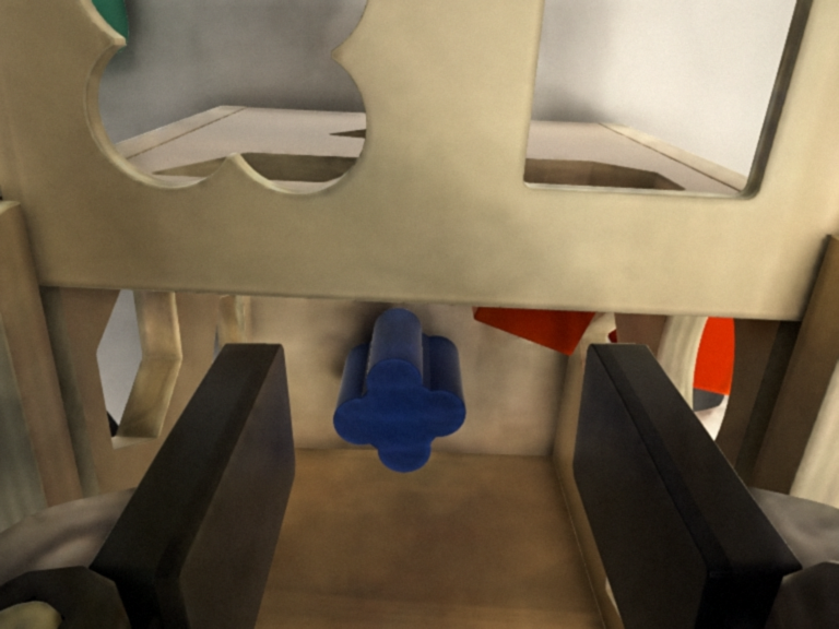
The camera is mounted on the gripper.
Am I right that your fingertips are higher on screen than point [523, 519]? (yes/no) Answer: Yes
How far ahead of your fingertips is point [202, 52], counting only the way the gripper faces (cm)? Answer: 14.8 cm
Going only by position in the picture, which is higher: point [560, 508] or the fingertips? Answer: The fingertips
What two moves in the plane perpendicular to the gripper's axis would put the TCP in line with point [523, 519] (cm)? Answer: 3.5 cm to the right, 11.1 cm down
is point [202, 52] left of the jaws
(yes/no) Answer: Yes
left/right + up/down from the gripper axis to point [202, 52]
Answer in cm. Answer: 7.3 cm to the left, 4.0 cm up
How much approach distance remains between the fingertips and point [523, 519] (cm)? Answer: 9.6 cm
